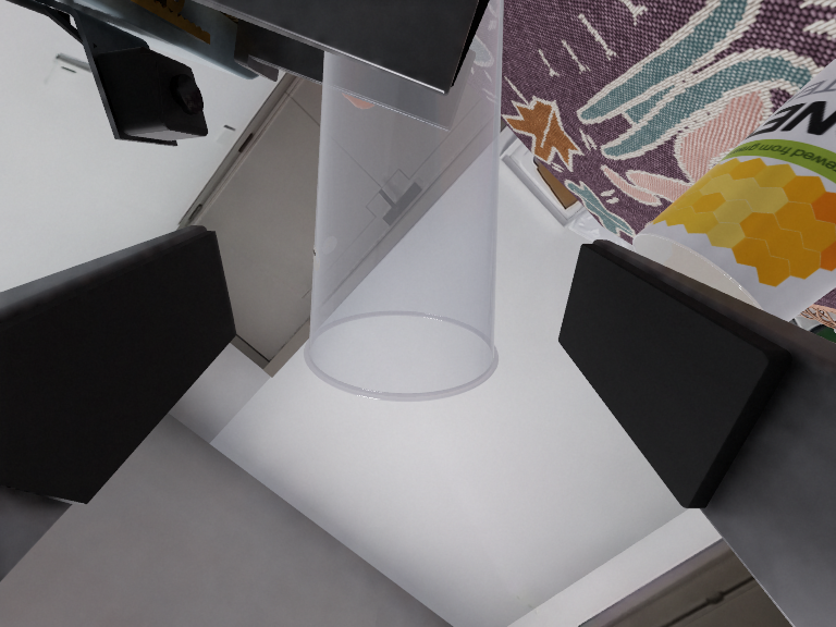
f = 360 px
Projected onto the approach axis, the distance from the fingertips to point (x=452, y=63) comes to 1.4 cm.
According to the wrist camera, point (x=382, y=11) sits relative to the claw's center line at 6.1 cm up.
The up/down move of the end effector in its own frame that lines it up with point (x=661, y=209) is 3.0 cm down.
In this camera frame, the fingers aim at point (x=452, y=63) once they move up.
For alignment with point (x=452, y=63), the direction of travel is right.
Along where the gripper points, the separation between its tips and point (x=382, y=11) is 1.6 cm.
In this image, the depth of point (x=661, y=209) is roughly 37.7 cm.
